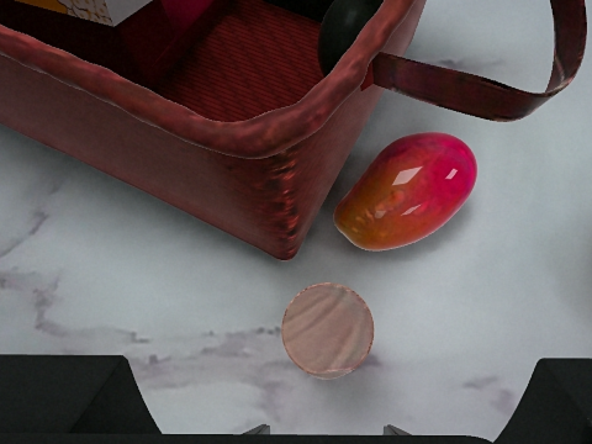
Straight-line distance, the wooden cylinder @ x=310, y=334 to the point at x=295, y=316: 0.01 m.
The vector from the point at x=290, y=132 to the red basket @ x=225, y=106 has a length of 0.22 m.
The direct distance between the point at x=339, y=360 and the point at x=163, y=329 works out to 0.16 m.
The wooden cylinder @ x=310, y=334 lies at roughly 0.20 m from the camera.
